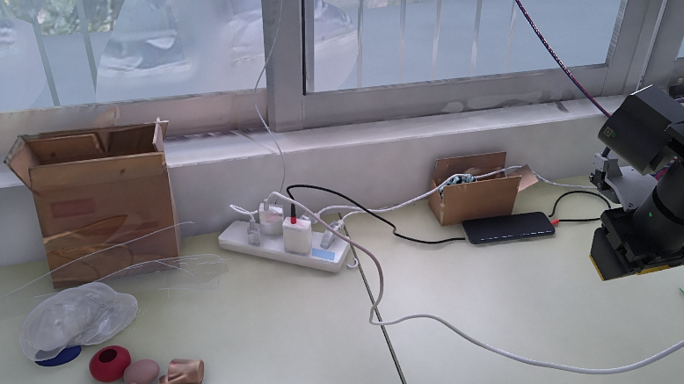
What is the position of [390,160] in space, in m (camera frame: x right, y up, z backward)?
(0.086, 0.056, -1.025)

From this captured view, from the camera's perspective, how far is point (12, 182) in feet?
2.93

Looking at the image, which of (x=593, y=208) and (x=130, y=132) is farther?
(x=593, y=208)

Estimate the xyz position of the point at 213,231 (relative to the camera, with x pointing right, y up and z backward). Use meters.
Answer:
(-0.225, -0.069, -1.022)

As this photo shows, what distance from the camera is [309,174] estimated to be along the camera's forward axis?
1.00m

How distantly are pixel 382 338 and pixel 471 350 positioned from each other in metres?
0.12

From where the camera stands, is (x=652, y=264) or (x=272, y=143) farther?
(x=272, y=143)

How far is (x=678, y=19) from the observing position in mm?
1083

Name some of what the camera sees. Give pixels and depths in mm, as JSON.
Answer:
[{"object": "clear plastic bag", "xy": [97, 285], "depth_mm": 787}, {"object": "black phone", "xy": [539, 221], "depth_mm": 1016}, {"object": "white power strip", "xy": [316, 258], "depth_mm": 926}, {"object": "small cardboard box", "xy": [502, 195], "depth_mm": 1013}]

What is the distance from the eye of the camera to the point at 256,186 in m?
0.99

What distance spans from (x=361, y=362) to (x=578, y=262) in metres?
0.41

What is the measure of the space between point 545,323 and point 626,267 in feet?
0.81

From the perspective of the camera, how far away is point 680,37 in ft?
3.63

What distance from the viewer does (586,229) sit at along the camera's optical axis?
1.01 meters

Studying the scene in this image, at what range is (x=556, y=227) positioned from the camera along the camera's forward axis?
1.02 meters

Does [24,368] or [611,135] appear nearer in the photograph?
[611,135]

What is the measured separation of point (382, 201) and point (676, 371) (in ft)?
1.74

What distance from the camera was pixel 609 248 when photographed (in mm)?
636
